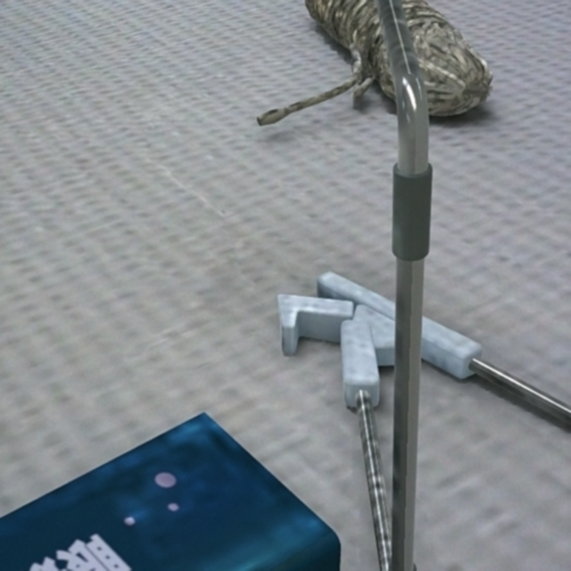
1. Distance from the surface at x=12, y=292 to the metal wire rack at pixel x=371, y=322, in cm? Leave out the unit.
14.5
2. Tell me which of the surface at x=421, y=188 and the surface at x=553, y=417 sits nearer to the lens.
surface at x=421, y=188
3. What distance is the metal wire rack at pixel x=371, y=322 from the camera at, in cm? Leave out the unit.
35.3
